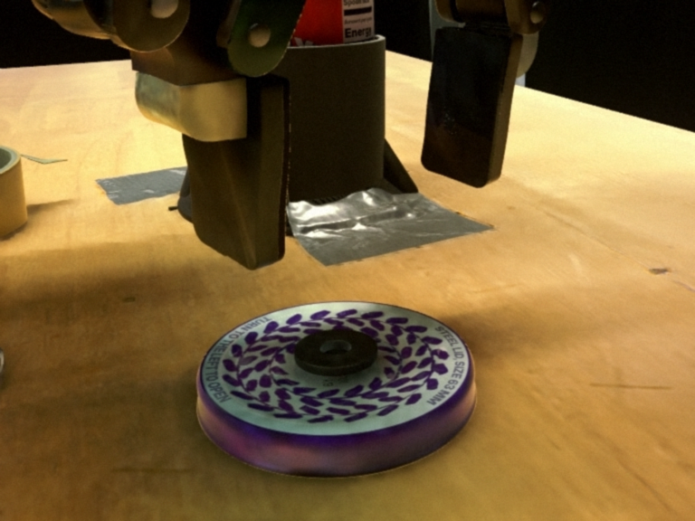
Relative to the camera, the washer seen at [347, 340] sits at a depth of 18.0 cm.
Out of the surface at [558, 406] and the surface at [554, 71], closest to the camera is the surface at [558, 406].
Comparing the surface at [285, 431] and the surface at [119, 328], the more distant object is the surface at [119, 328].
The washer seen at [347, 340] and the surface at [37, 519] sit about 7.6 cm from each other.
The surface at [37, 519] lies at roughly 14.2 cm from the camera.
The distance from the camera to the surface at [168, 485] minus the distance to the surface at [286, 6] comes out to 2.8 cm.
